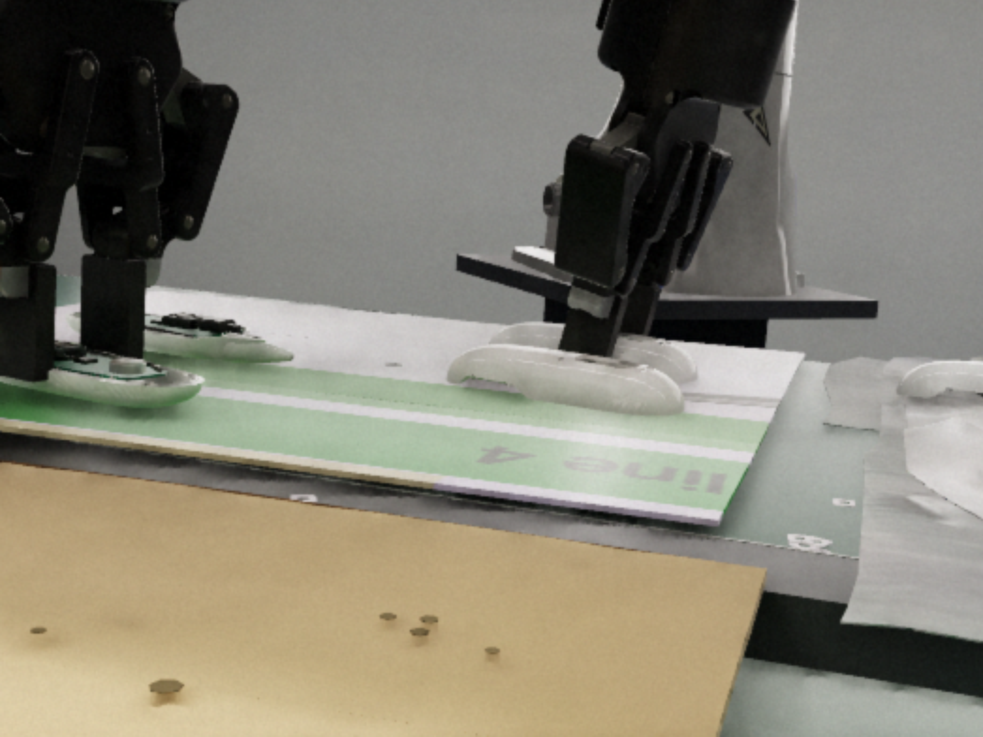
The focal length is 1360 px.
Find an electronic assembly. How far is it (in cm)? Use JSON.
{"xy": [228, 335], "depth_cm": 55.0}
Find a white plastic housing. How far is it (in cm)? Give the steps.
Location: (557, 380)
Opposite edges: (453, 361), (681, 396)
Apparent span = √((681 − 453)² + (396 − 361)²) = 231 px
True span ≈ 9.4 cm
Depth = focal length × true span ÷ apparent span = 1360 × 9.4 ÷ 231 = 55.3 cm
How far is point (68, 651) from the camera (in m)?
0.25
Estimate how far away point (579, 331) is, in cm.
58.2
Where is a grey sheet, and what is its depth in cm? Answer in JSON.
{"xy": [854, 386], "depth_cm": 63.0}
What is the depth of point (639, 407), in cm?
50.8
